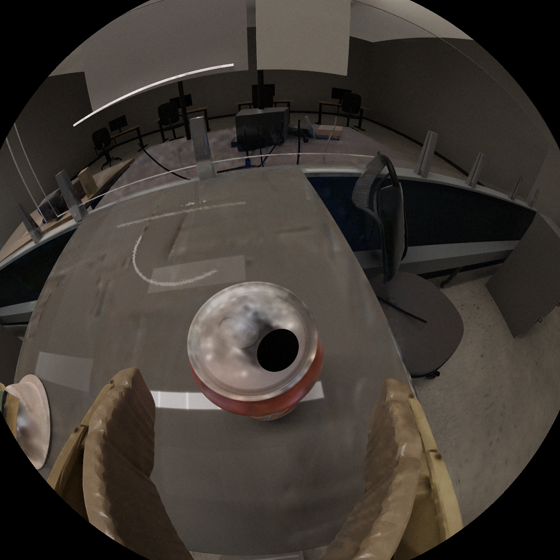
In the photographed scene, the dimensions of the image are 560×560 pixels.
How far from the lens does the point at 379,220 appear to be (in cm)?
40.4

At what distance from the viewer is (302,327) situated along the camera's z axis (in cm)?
8.9

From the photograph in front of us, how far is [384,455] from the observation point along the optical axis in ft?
0.151

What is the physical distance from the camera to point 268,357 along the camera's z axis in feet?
0.603

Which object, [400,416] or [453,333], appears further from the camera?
[453,333]

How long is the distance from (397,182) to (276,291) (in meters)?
0.717

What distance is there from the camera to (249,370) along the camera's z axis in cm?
7.7

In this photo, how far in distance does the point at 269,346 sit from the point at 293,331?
3.44 inches

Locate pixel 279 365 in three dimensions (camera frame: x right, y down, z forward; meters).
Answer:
(0.000, 0.076, 0.179)

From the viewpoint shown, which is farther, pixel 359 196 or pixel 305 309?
pixel 359 196

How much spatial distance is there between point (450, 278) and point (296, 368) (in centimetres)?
170.2

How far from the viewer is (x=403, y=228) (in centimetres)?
65.8

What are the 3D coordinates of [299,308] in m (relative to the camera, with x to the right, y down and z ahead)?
(0.009, 0.013, 0.095)

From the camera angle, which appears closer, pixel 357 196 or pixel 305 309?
pixel 305 309

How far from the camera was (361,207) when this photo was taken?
41.0cm

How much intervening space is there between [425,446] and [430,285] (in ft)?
3.194

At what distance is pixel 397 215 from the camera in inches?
21.92
